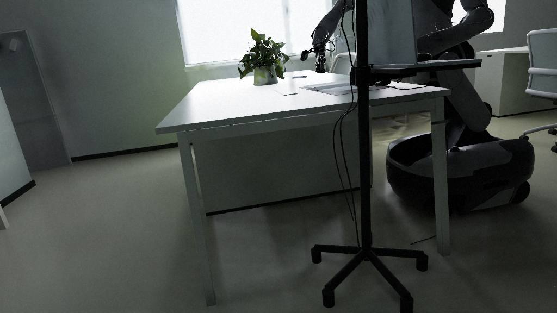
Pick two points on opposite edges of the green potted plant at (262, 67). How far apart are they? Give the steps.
Physical size: about 36.1 cm
Endpoints: (256, 85), (272, 39)
Size in the image = sqrt((272 - 256)^2 + (85 - 39)^2) = 49 px
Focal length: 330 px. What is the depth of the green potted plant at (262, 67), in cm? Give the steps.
Depth = focal length * physical size / size in the image = 330 * 36.1 / 49 = 243.1 cm
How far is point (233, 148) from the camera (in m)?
2.028
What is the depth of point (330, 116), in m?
1.317
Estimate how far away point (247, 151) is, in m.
2.050
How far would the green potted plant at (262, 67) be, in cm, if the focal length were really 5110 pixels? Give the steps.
Depth = focal length * physical size / size in the image = 5110 * 36.1 / 49 = 3764.7 cm
